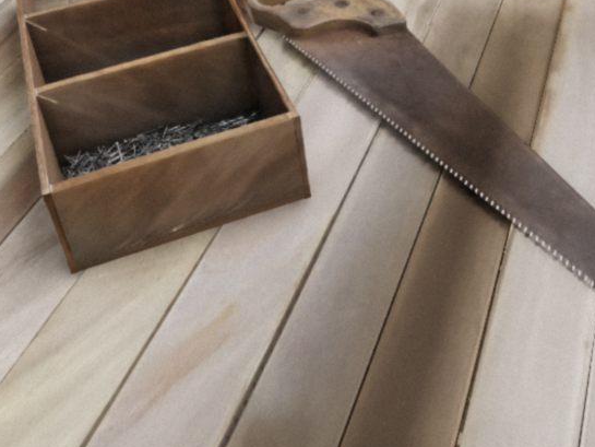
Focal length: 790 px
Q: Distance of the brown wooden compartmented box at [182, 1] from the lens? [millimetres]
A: Around 647 mm
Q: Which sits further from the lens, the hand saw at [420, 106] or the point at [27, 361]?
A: The hand saw at [420, 106]
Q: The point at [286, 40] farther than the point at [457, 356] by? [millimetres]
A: Around 231 mm
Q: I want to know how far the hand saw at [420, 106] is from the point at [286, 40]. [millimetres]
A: Around 157 mm
